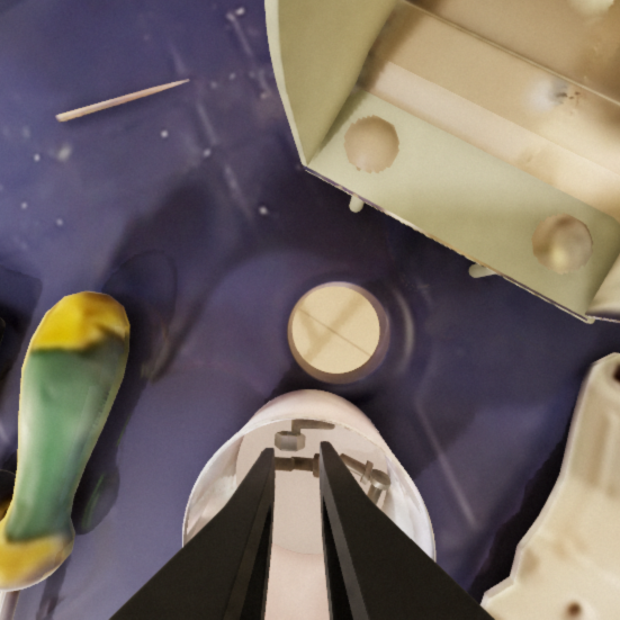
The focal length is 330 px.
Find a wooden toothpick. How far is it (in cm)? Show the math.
Location: (73, 114)
Edge pixels: (56, 119), (188, 79)
Size in pixels = sqrt((188 - 56)**2 + (119 - 79)**2) = 138 px
Real size ~ 5.7 cm
Distance = focal length * real size / size in pixels = 330 * 5.7 / 138 = 13.6 cm
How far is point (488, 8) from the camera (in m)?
0.081
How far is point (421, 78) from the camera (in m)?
0.076
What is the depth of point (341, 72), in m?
0.067
